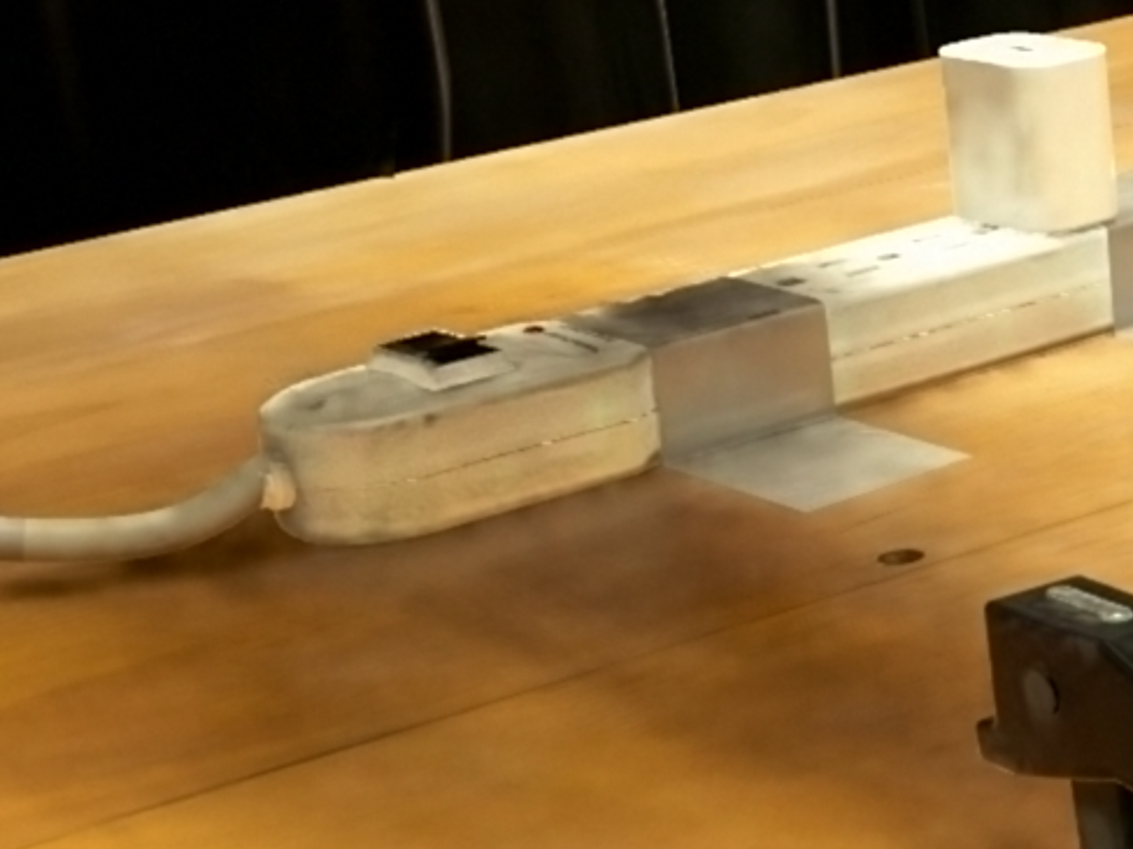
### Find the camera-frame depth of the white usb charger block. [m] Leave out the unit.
0.848

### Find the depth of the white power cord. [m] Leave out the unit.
0.738

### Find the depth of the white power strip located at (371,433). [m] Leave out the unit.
0.746

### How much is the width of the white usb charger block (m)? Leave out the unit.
0.042

